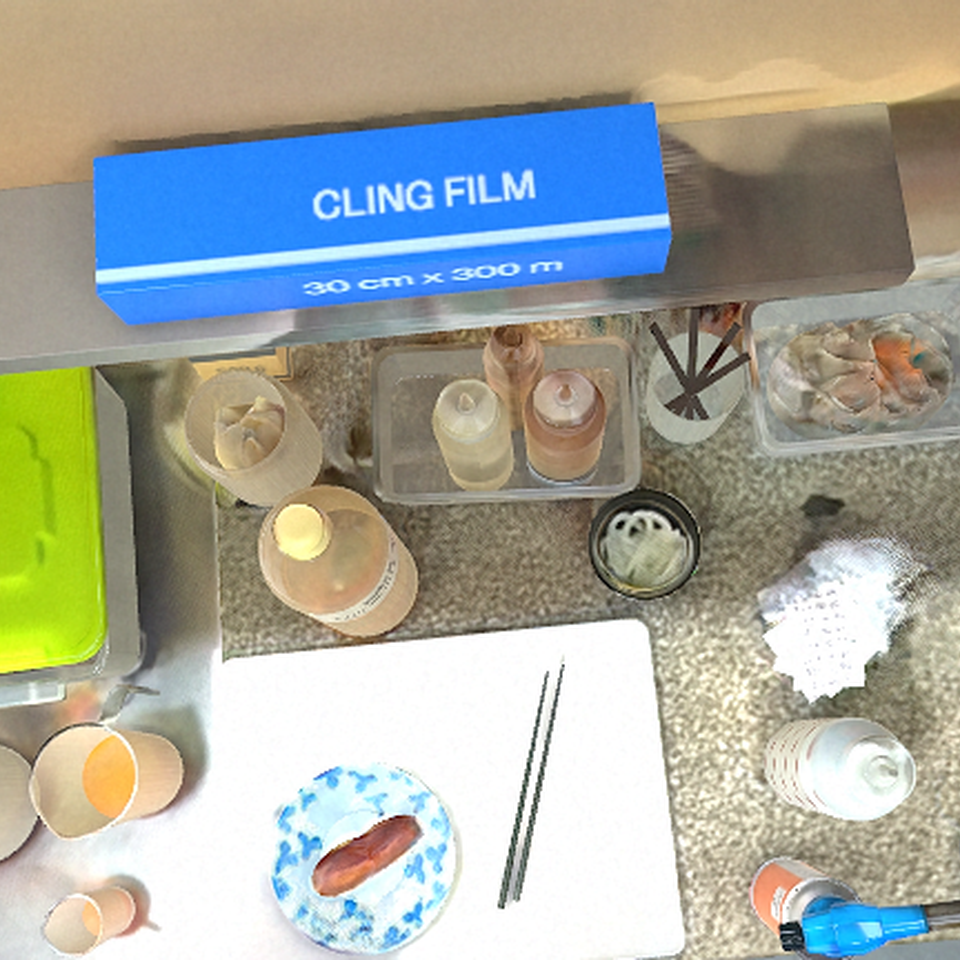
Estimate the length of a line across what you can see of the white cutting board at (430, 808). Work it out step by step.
Physical span: about 40.1 cm
Edges: (224, 829), (666, 785)
Span in pixels = sqrt((666 - 224)^2 + (829 - 785)^2) = 444 px
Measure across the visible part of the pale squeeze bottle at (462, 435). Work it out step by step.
Physical span: about 6.3 cm
Edges: (435, 439), (510, 430)
Span in pixels = sqrt((510 - 435)^2 + (439 - 430)^2) = 76 px
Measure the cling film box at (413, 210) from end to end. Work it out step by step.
Physical span: about 36.1 cm
Edges: (95, 242), (664, 186)
Span in pixels = sqrt((664 - 95)^2 + (242 - 186)^2) = 572 px
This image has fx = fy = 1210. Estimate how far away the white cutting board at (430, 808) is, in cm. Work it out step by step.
Distance = focal length * physical span / span in pixels = 1210 * 40.1 / 444 = 109.3 cm
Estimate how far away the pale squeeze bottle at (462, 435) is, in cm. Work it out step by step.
Distance = focal length * physical span / span in pixels = 1210 * 6.3 / 76 = 100.3 cm
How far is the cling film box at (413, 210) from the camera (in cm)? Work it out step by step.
Distance = focal length * physical span / span in pixels = 1210 * 36.1 / 572 = 76.4 cm
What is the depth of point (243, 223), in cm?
76.6
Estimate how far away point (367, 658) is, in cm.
112.5
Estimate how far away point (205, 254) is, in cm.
76.2
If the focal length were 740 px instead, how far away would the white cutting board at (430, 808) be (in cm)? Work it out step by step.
Distance = focal length * physical span / span in pixels = 740 * 40.1 / 444 = 66.8 cm
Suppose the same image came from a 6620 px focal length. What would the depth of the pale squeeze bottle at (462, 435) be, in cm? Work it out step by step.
Distance = focal length * physical span / span in pixels = 6620 * 6.3 / 76 = 548.8 cm
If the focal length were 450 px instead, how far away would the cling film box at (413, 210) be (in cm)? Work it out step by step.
Distance = focal length * physical span / span in pixels = 450 * 36.1 / 572 = 28.4 cm
